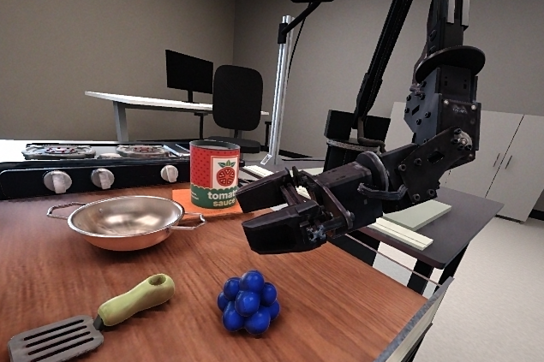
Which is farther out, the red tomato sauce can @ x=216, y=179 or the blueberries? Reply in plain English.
Comparing the red tomato sauce can @ x=216, y=179 with the blueberries, the object at greater depth is the red tomato sauce can.

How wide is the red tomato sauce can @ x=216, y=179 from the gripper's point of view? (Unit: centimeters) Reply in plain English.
The red tomato sauce can @ x=216, y=179 is approximately 6.2 cm in width.

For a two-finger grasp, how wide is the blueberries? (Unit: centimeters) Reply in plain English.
The width of the blueberries is 4.1 cm.

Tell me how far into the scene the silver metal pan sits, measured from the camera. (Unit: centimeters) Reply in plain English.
From the lens, the silver metal pan is about 27.6 cm away.

